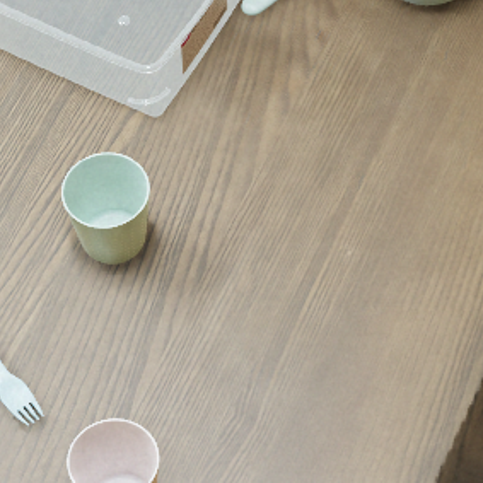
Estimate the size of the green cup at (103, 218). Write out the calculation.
Real span ≈ 10.0 cm
Opposite edges: (100, 262), (108, 152)
Apparent span = √((108 − 100)² + (262 − 152)²) = 110 px
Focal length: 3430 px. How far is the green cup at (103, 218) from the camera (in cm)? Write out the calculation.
Distance from the camera = focal length × real span / apparent span = 3430 × 10.0 / 110 = 311.8 cm
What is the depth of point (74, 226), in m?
2.97
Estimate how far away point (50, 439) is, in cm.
292.4
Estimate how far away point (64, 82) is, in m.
3.12
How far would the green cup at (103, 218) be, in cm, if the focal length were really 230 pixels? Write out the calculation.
Distance from the camera = focal length × real span / apparent span = 230 × 10.0 / 110 = 20.9 cm
